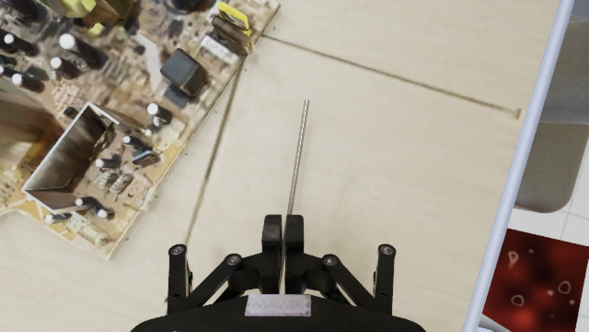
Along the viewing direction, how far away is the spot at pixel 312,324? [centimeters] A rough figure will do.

9 cm

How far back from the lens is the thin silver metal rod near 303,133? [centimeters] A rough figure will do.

15 cm

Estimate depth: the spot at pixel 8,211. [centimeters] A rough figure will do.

18 cm

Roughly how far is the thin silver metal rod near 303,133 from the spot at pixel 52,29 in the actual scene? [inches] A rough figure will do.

6 in

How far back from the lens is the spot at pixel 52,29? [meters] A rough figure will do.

0.18 m

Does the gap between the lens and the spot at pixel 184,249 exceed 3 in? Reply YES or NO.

YES

